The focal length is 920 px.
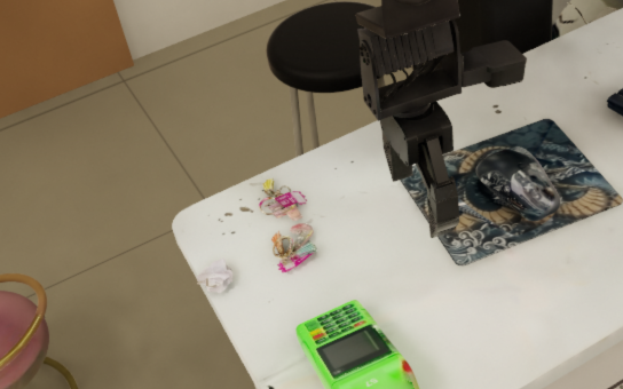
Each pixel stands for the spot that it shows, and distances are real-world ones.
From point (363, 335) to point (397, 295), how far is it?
0.105 metres

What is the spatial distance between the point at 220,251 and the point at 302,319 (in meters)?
0.159

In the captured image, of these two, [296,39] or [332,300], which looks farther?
[296,39]

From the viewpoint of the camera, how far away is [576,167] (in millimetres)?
1161

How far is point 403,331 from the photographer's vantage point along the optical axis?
102.0 cm

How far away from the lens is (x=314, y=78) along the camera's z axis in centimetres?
188.3

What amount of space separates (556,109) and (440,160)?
36.4 centimetres

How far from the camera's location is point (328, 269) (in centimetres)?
110.2

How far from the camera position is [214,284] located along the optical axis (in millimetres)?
1089

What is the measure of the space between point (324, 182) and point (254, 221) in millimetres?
108

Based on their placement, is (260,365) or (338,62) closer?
(260,365)

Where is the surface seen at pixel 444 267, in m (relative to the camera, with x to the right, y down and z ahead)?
(0.157, 0.085, 1.077)

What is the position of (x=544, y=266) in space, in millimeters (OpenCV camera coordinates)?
(269, 83, 1056)

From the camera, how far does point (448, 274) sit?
1.069m

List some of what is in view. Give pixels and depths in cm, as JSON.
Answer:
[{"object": "key chain", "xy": [302, 251], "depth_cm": 111.1}, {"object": "black mouse", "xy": [527, 189], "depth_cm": 110.6}]

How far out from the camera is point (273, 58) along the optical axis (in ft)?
6.392

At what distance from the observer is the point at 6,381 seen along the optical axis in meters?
1.943
